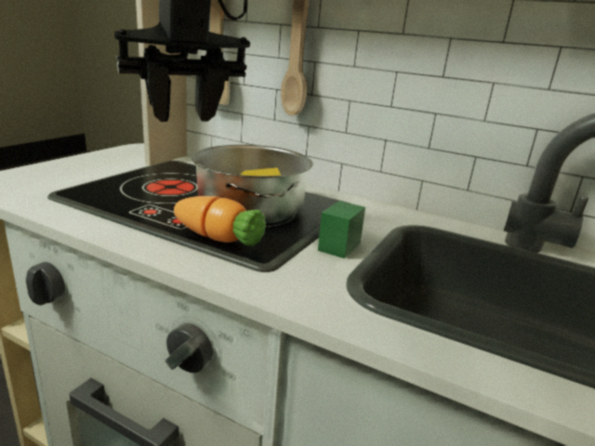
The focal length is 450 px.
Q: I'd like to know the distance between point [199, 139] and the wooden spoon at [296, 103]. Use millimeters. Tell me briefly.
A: 178 millimetres
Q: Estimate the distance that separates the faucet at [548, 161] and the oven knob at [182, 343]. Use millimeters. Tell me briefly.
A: About 353 millimetres apart.
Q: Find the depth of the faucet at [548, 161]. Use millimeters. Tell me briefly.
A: It's 404 millimetres away.
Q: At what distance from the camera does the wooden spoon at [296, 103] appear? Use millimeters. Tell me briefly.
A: Somewhere near 525 millimetres.
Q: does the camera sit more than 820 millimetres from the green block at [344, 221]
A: No
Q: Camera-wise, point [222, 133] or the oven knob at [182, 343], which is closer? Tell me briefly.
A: The oven knob at [182, 343], it seems.
